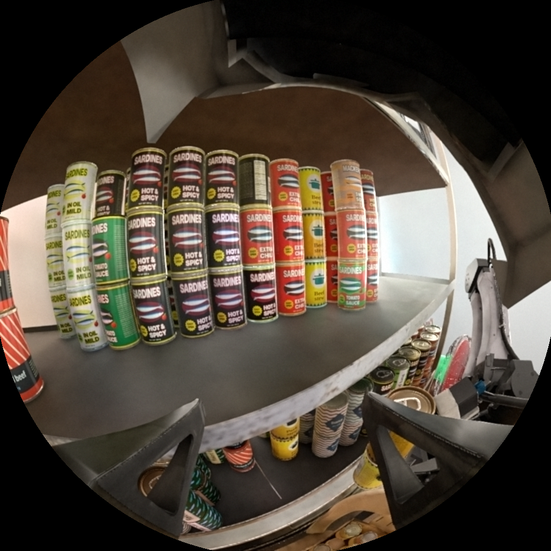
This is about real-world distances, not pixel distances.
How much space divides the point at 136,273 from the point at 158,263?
32 mm

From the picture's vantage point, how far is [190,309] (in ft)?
0.764

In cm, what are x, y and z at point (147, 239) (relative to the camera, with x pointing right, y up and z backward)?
(-15.5, 4.4, -19.8)

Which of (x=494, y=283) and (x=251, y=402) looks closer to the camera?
(x=251, y=402)

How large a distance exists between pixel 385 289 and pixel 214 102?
512 millimetres

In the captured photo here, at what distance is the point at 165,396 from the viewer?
4.88 inches

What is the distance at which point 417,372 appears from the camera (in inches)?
13.46

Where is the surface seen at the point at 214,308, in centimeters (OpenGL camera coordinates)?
(-8.7, -4.7, -26.8)

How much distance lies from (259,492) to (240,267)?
40.8 cm

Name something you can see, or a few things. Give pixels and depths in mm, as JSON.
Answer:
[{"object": "black sardine can", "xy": [192, 161], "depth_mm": 211}, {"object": "yellow can", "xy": [289, 452], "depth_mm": 261}, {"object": "red green sardine can", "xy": [350, 280], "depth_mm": 309}, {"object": "grey orange fish can", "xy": [343, 181], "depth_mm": 286}]

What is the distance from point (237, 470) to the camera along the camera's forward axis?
0.771 ft

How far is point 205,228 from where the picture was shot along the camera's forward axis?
25.7cm

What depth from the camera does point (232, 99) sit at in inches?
5.81

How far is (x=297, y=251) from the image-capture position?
0.306 m

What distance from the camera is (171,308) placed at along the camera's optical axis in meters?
0.274

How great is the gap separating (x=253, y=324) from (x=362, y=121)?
0.339 m

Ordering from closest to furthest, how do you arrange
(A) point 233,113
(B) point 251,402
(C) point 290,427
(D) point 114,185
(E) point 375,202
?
(B) point 251,402, (A) point 233,113, (D) point 114,185, (C) point 290,427, (E) point 375,202

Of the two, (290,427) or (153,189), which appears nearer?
(153,189)
